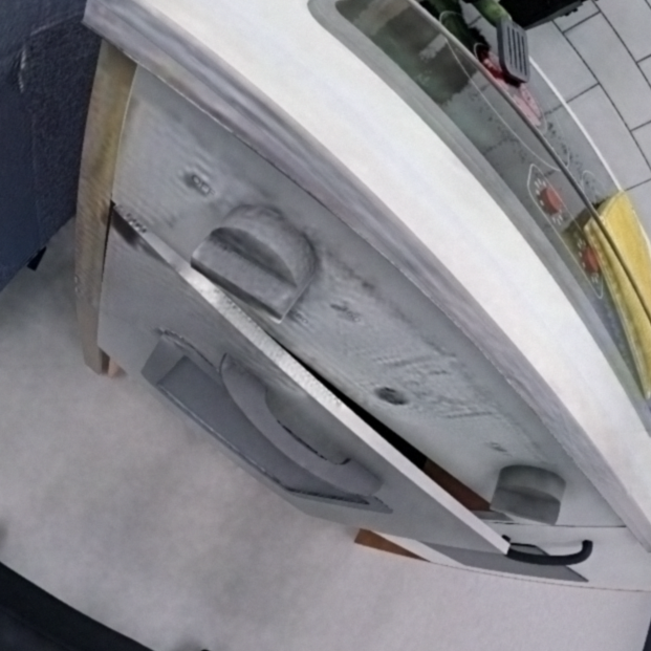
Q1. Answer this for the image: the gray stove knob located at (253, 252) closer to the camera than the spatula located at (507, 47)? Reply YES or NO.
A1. YES

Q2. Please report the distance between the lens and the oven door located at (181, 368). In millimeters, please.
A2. 300 mm

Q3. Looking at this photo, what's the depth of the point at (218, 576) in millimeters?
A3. 639 mm

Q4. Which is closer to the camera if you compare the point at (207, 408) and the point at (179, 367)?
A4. the point at (179, 367)

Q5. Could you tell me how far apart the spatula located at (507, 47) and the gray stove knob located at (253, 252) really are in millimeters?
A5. 175 mm

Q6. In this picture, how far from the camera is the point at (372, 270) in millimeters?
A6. 134 mm

